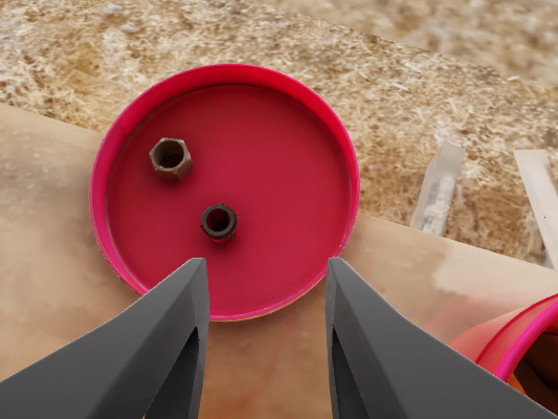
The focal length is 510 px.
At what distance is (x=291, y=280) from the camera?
8.86 inches

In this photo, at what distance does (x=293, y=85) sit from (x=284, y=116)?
0.65 inches

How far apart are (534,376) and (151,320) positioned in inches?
7.22

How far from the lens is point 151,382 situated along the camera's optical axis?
6.7 centimetres

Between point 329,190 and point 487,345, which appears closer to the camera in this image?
point 487,345

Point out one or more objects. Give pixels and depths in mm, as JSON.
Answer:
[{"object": "small dark bushing", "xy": [210, 218], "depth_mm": 222}]

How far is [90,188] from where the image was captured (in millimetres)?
222

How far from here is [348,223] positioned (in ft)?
0.758

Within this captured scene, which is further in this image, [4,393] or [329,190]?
[329,190]

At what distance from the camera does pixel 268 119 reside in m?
0.247

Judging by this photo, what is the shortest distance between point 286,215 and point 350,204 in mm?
30

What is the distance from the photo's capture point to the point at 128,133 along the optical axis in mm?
244

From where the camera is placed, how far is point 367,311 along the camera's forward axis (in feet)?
0.242

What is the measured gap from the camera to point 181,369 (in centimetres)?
9.4

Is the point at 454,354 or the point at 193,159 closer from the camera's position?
the point at 454,354

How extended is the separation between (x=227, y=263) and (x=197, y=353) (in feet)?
0.434

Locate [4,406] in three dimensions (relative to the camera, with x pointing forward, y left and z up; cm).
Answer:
(5.0, 2.7, -1.9)

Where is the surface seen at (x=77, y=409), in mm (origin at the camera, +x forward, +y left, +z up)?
(49, 19, -19)
